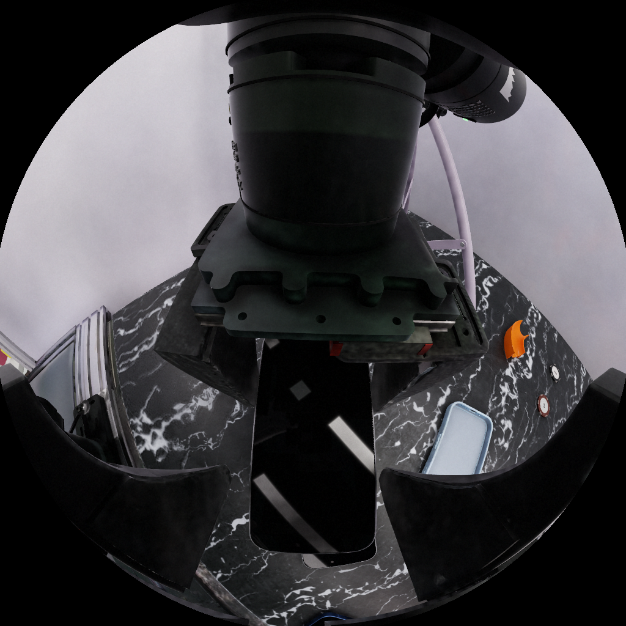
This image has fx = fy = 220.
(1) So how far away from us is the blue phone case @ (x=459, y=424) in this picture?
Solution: ~7.7 inches
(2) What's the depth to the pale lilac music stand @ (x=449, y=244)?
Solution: ~8.0 inches
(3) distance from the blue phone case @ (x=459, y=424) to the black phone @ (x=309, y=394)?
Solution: ~8.0 inches
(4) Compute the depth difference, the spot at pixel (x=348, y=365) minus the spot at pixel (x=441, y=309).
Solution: ~3.1 inches
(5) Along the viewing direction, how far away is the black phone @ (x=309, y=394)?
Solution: ~4.9 inches
